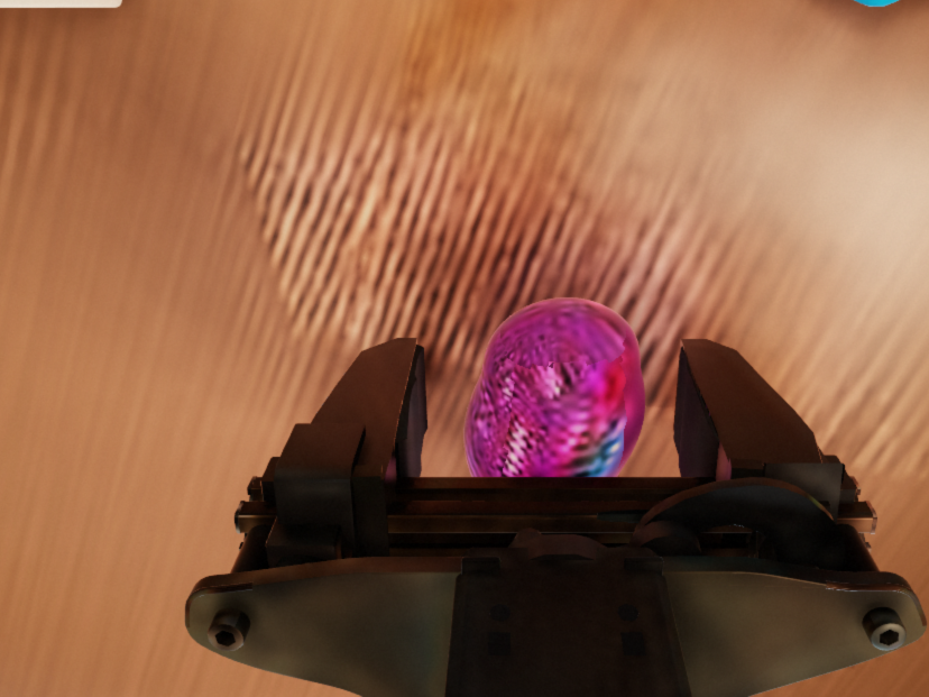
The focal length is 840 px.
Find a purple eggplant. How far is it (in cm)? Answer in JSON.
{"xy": [573, 401], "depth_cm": 14.6}
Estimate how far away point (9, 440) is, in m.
0.191
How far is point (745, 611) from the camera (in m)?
0.116
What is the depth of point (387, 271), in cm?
17.4
